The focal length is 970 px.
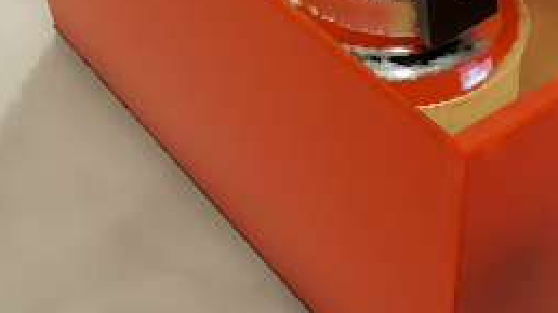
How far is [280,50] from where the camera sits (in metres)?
0.200

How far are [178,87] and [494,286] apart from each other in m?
0.113

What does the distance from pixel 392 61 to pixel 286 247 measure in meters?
0.057

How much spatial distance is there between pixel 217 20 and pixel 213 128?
4.4 centimetres

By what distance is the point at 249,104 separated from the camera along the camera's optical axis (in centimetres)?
22.8

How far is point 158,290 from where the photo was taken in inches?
10.63

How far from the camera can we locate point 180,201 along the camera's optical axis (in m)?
0.292

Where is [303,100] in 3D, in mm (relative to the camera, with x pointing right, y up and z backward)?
(5, 12, -201)

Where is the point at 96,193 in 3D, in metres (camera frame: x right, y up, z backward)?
(-0.053, -0.011, -0.297)

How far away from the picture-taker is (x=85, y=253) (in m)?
0.281

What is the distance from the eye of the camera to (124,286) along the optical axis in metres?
0.272

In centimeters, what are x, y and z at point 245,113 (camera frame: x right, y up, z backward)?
(-0.8, 1.0, -23.3)

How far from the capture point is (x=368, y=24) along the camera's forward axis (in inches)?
9.96

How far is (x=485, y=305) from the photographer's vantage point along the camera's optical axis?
193mm

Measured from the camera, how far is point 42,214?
0.293 m
